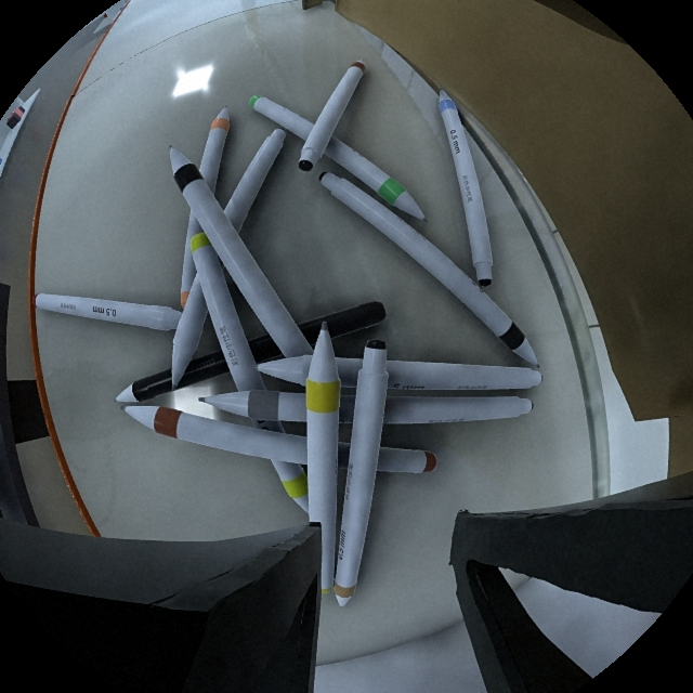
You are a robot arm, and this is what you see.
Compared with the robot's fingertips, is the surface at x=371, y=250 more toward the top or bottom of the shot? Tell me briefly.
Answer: The surface at x=371, y=250 is nearer the top of the shot than the robot's fingertips.
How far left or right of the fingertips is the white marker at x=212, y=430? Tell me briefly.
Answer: Approximately 55 mm to the left.
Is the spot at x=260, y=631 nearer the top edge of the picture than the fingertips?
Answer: No.
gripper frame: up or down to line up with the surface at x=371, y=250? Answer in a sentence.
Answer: For pointing at the surface at x=371, y=250, the required vertical shift in the gripper's frame is up.
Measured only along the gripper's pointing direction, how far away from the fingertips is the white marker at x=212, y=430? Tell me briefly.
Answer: 28 mm in the pointing direction.
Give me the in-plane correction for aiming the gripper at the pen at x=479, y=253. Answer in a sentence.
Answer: I'd say 50 mm to the right and 95 mm up.
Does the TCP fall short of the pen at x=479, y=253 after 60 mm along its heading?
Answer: No.
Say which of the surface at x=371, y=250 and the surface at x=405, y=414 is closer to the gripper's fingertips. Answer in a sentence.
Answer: The surface at x=405, y=414 — that one's closer.
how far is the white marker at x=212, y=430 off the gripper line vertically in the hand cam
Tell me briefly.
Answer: 22 mm up in the tool frame.
